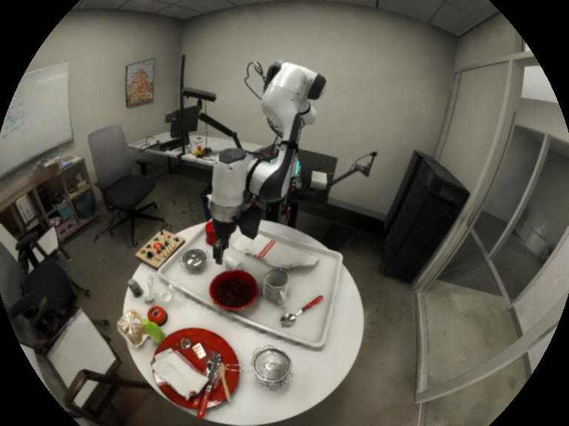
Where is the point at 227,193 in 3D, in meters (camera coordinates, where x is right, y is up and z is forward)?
(-0.137, 0.047, 0.473)

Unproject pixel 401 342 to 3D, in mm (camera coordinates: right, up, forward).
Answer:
(907, -1004, 1165)

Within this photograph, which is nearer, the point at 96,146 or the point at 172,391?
the point at 172,391

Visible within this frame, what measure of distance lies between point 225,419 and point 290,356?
0.900 ft

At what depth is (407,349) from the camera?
43.74 inches

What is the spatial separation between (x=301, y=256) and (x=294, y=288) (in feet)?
0.543

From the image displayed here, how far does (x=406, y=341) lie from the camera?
3.844 ft

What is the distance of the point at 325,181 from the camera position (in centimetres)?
109.6

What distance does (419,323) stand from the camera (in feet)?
4.142

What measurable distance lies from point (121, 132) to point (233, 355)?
2.236 metres

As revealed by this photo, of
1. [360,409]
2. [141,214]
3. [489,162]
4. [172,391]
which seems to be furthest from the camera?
[141,214]

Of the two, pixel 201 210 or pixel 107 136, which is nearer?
pixel 107 136

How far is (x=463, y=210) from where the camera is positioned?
1151 millimetres

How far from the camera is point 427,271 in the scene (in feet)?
4.761

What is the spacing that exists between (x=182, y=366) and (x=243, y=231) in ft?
1.402

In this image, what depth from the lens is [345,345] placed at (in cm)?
54.2

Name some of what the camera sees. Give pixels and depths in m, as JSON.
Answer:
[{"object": "desk chair", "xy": [110, 163], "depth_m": 1.475}, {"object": "folded cloth", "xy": [190, 383], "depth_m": 0.353}, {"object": "red plate", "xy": [207, 339], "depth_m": 0.495}, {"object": "wooden busy board", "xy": [164, 242], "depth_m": 0.776}, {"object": "guest chair", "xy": [110, 361], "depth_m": 0.500}]

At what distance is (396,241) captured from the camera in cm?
168.8
